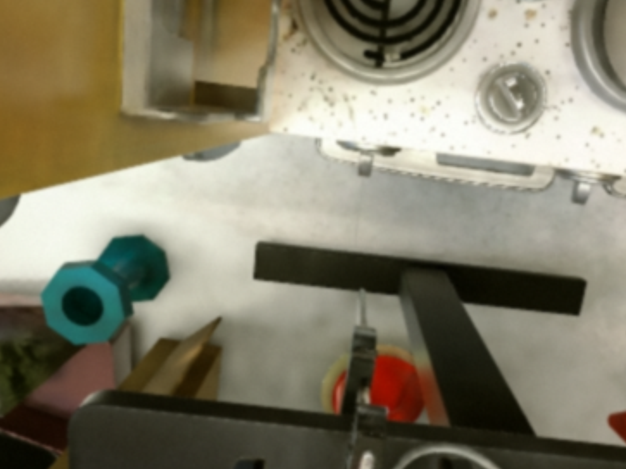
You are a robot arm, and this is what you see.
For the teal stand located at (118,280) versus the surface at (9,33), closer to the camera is the surface at (9,33).
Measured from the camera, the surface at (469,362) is 62 cm away.
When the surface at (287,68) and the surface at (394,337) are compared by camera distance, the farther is the surface at (394,337).
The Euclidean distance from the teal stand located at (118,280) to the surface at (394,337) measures 51 cm.
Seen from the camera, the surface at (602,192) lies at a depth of 98 cm.
